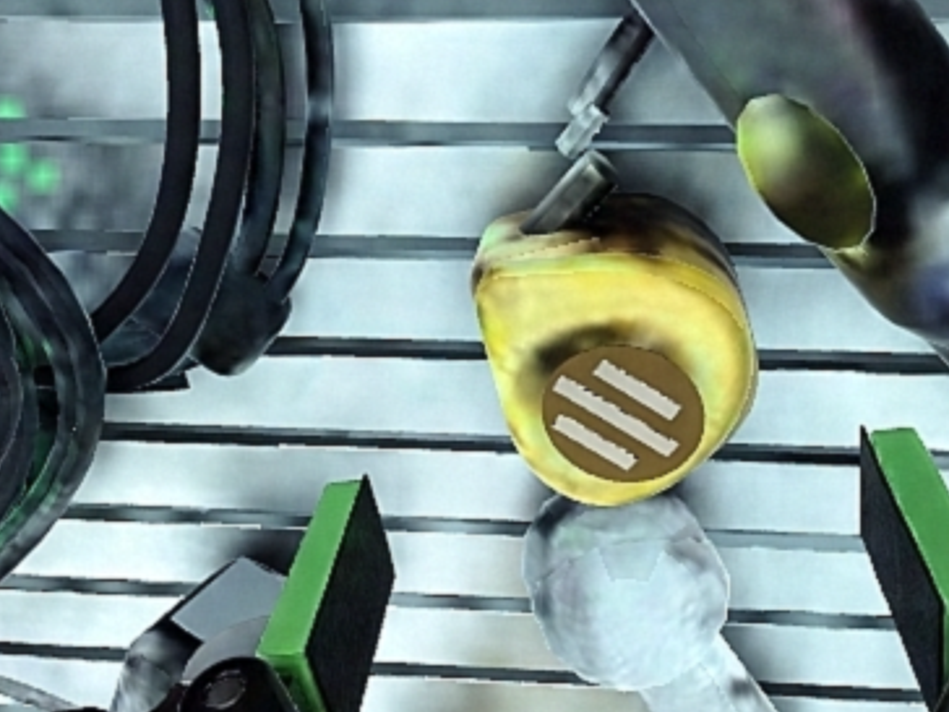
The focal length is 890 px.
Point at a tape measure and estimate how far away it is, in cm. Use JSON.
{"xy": [640, 353], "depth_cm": 18.6}
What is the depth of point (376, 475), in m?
0.260
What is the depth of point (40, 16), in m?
0.215
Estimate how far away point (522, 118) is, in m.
0.213
